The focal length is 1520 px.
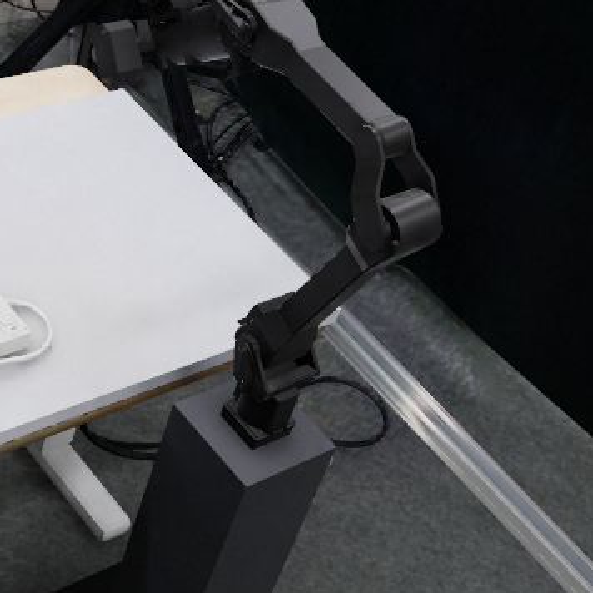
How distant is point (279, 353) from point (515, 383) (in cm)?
135.5

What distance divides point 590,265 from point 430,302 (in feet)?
1.328

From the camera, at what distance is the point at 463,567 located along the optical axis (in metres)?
2.535

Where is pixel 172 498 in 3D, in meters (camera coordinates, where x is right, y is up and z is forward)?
(-0.149, -0.242, 1.803)

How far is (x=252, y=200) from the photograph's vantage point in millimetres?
3123

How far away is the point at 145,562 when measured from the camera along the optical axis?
1889 mm

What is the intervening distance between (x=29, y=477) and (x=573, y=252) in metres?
1.062

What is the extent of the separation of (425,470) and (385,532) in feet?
0.594

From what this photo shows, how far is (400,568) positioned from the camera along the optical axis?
2.491m

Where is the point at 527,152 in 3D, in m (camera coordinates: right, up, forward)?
(0.417, 0.260, 2.783)

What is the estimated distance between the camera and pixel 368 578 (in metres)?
2.456

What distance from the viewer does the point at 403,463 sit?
2677 millimetres

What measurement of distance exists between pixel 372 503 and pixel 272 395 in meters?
0.945

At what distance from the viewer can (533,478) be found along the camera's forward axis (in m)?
2.743

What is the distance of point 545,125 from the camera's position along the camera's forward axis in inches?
107.82

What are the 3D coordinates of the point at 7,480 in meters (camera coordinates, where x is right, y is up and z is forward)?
(-0.461, -0.293, 2.392)

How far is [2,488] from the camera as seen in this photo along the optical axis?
2.376m
